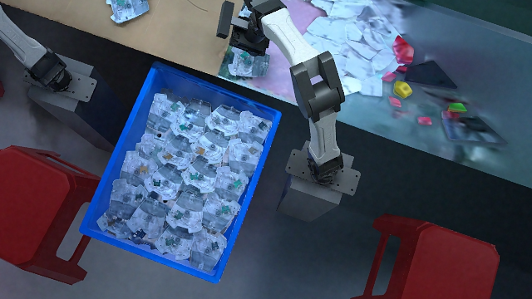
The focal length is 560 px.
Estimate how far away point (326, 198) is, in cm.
151.8
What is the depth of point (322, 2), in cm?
162.0
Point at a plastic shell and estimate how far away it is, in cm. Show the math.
Position in the image: (212, 121)
Opposite edges: (211, 113), (239, 125)
Size in the image = sqrt((239 - 211)**2 + (125 - 113)**2) = 30 px
True size ~ 9.2 cm
Depth = focal length * true size / size in the image = 560 * 9.2 / 30 = 171.7 cm
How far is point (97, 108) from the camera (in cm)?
171.2
